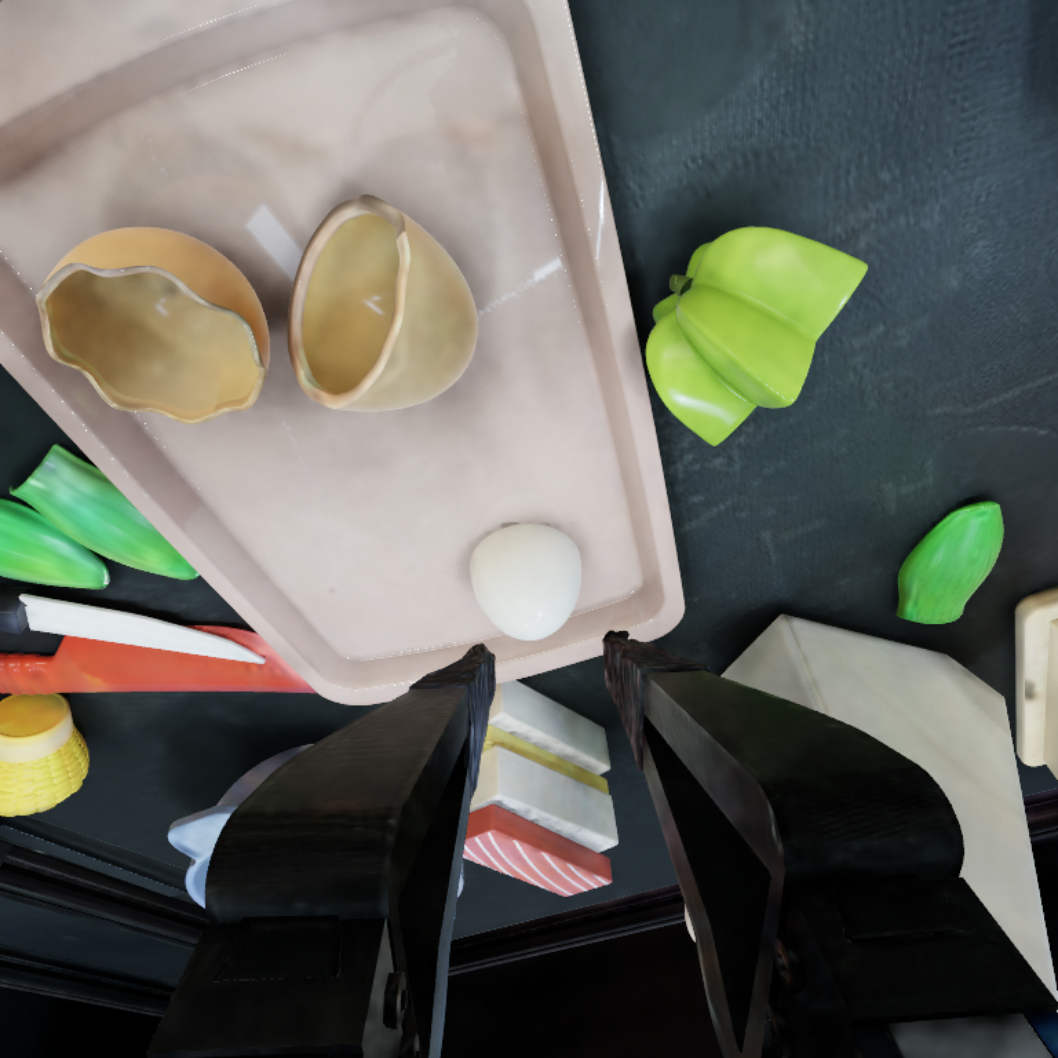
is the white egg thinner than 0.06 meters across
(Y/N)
Y.

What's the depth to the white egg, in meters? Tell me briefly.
0.198 meters, roughly.

